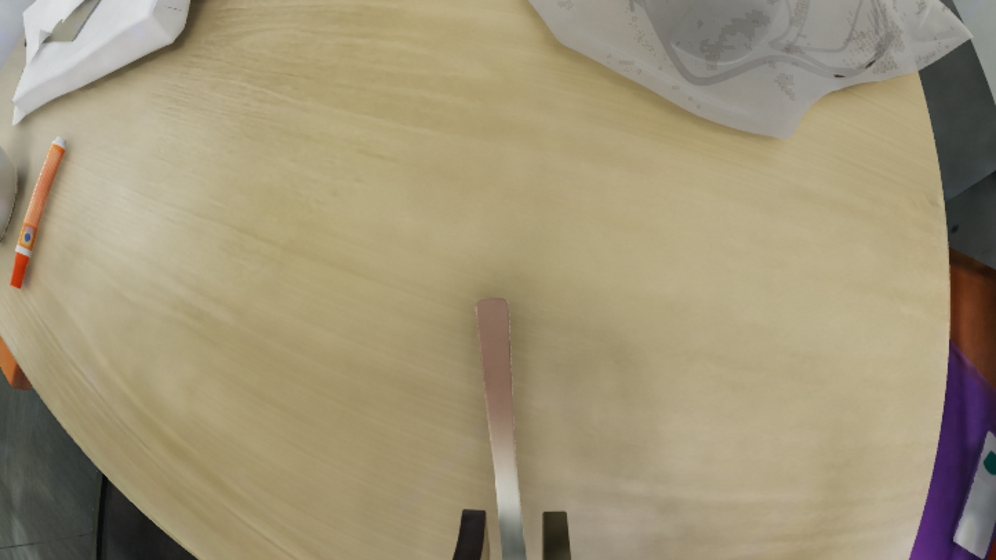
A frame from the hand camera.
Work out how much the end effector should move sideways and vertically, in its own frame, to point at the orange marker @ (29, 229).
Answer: left: 39.7 cm, then up: 8.6 cm
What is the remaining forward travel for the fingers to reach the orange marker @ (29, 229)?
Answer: 8.3 cm
